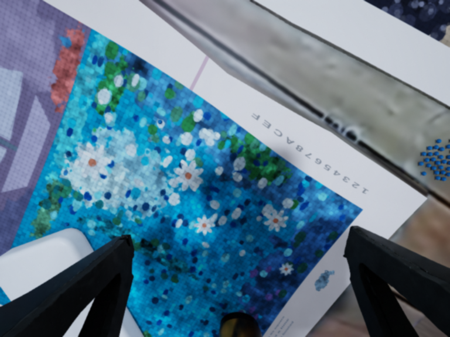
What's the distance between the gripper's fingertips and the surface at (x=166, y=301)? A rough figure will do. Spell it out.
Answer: Eleven centimetres
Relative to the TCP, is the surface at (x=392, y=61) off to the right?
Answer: Yes
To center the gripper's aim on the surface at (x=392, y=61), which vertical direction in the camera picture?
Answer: Up
